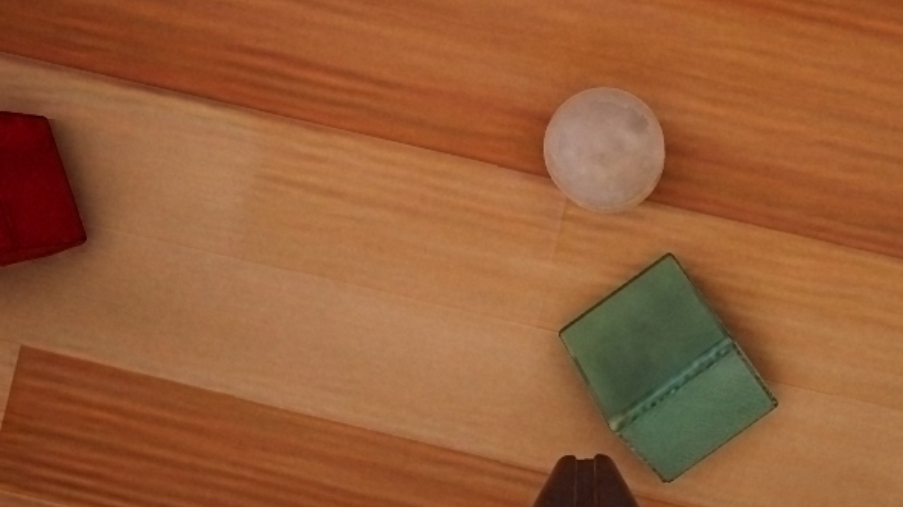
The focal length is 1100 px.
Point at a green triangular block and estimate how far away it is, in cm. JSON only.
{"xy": [689, 370], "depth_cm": 21.5}
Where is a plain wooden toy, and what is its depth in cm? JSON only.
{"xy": [597, 156], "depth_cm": 17.6}
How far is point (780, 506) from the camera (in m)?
0.23
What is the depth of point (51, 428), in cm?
23.9
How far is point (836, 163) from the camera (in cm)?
23.5
